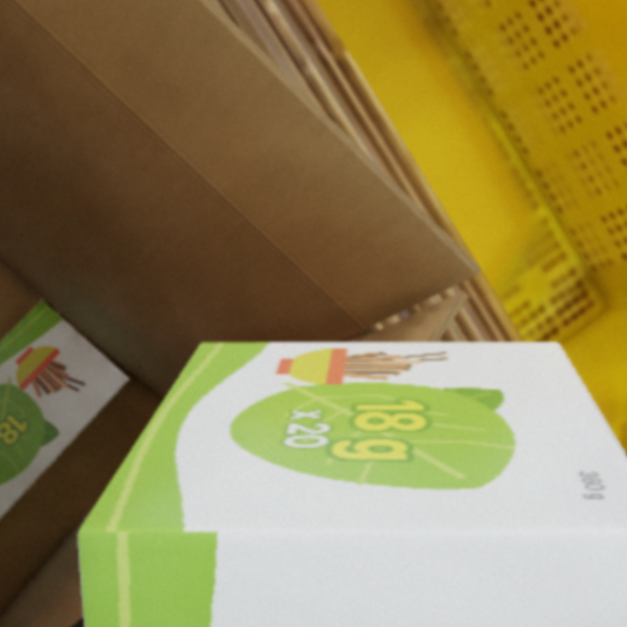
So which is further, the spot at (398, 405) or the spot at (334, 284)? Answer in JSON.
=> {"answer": "spot at (334, 284)"}
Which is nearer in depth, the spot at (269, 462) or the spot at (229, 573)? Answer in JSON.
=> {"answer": "spot at (229, 573)"}
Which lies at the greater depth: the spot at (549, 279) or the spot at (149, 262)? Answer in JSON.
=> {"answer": "spot at (549, 279)"}
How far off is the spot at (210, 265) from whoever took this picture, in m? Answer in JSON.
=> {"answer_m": 0.522}
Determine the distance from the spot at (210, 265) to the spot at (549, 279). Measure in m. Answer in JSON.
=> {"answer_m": 0.735}
